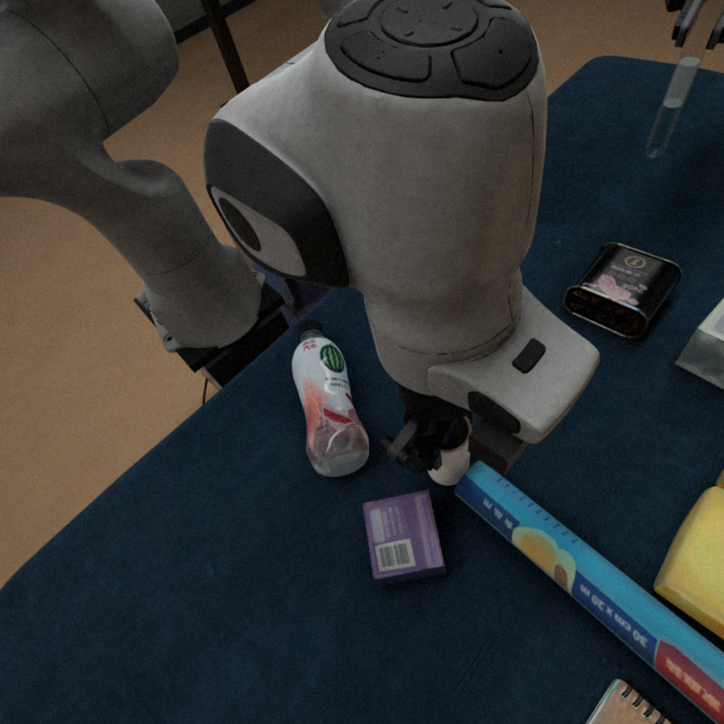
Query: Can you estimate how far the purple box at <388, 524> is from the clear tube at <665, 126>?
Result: about 52.6 cm
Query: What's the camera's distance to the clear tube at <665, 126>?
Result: about 47.9 cm
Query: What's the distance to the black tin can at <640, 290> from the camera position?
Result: about 50.5 cm
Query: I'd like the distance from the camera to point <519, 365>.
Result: about 22.6 cm
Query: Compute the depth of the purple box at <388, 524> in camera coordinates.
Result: about 41.5 cm
